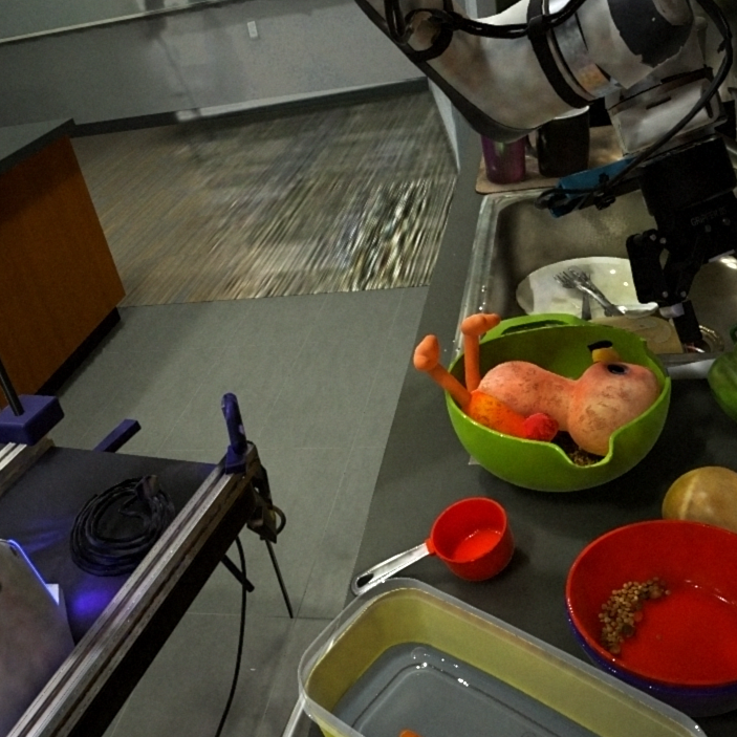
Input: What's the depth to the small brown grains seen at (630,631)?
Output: 54.8 cm
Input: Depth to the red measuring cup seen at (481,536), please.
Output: 65.7 cm
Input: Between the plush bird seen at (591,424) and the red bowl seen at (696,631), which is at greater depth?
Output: the plush bird
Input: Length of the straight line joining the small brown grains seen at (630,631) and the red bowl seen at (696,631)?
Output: 4.3 cm
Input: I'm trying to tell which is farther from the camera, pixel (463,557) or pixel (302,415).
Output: pixel (302,415)
